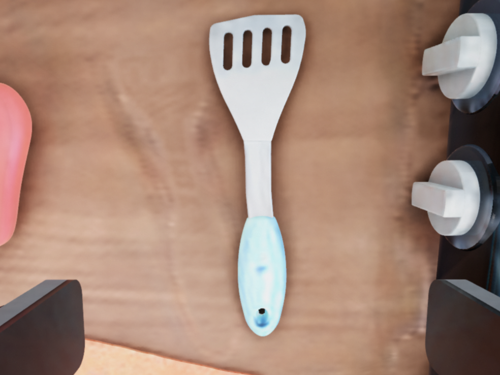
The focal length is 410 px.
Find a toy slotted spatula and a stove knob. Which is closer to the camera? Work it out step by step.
Toy slotted spatula: at (257, 256), depth ~ 16.1 cm
Stove knob: at (456, 64), depth ~ 13.5 cm
Depths: 13.5 < 16.1
Closer to the camera: stove knob
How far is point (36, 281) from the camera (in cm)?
17.5
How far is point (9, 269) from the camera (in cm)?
17.4
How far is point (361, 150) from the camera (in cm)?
16.8
